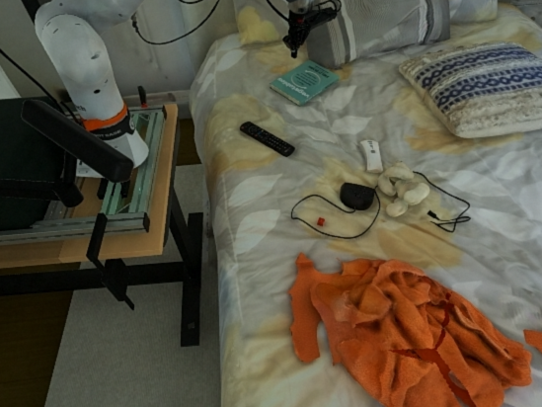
Give the depth of the black tv remote at <267, 136> relative to the camera. Roughly is fine.
I'd estimate 116 centimetres.
Taking depth into account, what's the distance between the black tv remote at <267, 136> and the teal book at <302, 81>? Roughly is fine.
About 36 centimetres.
From where this photo was taken, how far away is the orange cloth at <354, 303>? Roughly is fine.
Maybe 67 centimetres.
Which is the closer of the two, the point at <438, 232> or the white remote at <370, 155>?
Going with the point at <438, 232>.
